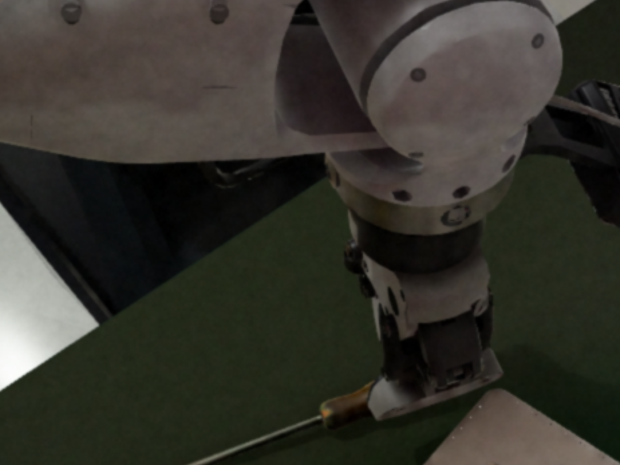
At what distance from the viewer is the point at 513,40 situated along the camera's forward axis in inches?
27.48

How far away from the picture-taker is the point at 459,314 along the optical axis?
2.772 ft

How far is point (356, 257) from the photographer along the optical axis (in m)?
0.889

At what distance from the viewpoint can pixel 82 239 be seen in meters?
1.653

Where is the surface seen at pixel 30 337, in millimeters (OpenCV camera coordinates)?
(-187, 70, 1374)

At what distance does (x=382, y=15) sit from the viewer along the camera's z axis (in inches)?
27.77

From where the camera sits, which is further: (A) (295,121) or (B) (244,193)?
(B) (244,193)

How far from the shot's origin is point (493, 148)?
0.749m

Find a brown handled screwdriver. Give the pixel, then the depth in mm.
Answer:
(355, 402), 943 mm

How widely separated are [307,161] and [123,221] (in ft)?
0.482

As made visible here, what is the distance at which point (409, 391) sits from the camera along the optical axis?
2.931ft

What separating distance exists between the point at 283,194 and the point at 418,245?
0.717m

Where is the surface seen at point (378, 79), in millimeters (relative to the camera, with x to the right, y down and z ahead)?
(24, -53, 705)

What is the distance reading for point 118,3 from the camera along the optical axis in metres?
0.672

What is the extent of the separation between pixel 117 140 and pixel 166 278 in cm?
77.3

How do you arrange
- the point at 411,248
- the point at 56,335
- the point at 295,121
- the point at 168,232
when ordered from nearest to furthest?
1. the point at 295,121
2. the point at 411,248
3. the point at 56,335
4. the point at 168,232

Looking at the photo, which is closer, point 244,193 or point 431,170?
point 431,170

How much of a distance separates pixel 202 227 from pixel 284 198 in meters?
0.067
